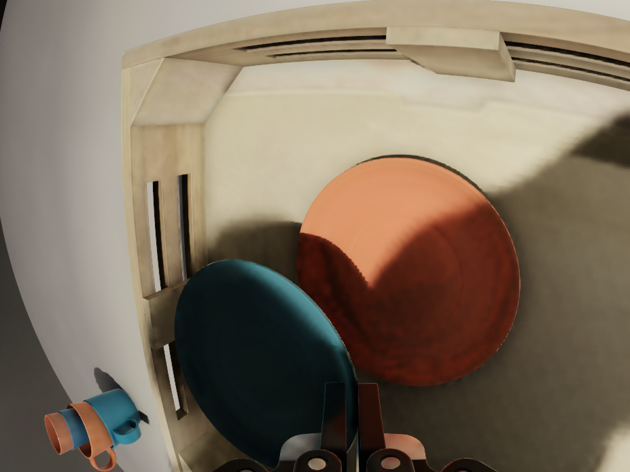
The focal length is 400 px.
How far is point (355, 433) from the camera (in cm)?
14.1
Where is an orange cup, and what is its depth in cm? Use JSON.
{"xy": [103, 436], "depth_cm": 31.6}
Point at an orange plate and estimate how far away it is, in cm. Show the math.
Position in the image: (446, 274)
Opposite edges: (344, 171), (479, 367)
Apparent size = sqrt((479 - 344)^2 + (367 - 171)^2) = 238 px
Real size ≈ 9.8 cm
Depth = focal length * real size / apparent size = 400 * 9.8 / 238 = 16.5 cm
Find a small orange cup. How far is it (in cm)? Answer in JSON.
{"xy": [59, 438], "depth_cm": 28.3}
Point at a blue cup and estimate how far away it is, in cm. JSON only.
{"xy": [124, 413], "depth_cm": 34.2}
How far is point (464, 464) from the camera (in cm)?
9.2
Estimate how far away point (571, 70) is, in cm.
10.3
